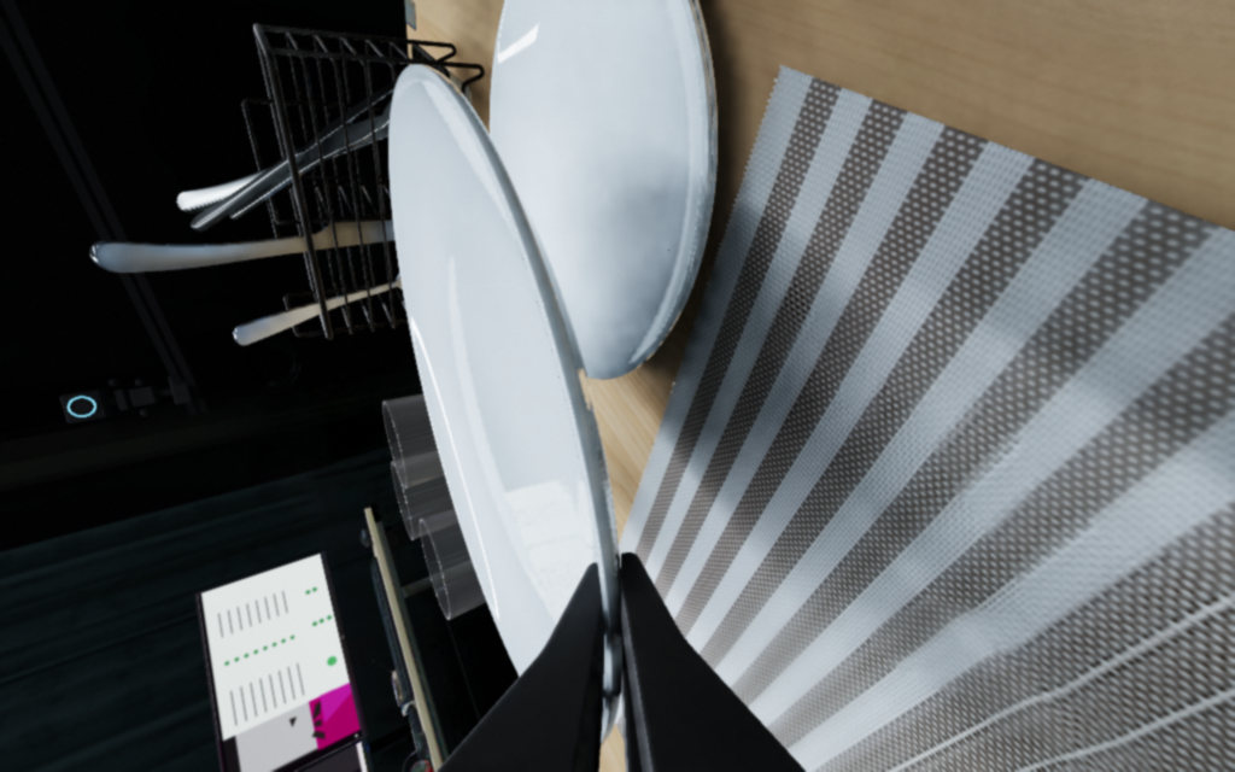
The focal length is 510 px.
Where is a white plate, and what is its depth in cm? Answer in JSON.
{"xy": [469, 320], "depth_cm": 18.7}
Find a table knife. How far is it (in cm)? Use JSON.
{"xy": [210, 256], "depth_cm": 30.7}
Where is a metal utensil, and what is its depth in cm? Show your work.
Location: (300, 314)
Endpoints: (234, 337), (320, 309)
Size in pixels = √((320 - 234)² + (337 - 309)²) = 90 px
Actual size ≈ 6.1 cm
Distance from the camera = focal length × actual size / size in pixels = 510 × 6.1 / 90 = 34.6 cm
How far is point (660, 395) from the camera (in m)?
0.259
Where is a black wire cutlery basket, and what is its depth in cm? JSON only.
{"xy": [422, 57], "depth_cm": 36.4}
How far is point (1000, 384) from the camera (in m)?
0.128
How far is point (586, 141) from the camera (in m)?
0.246
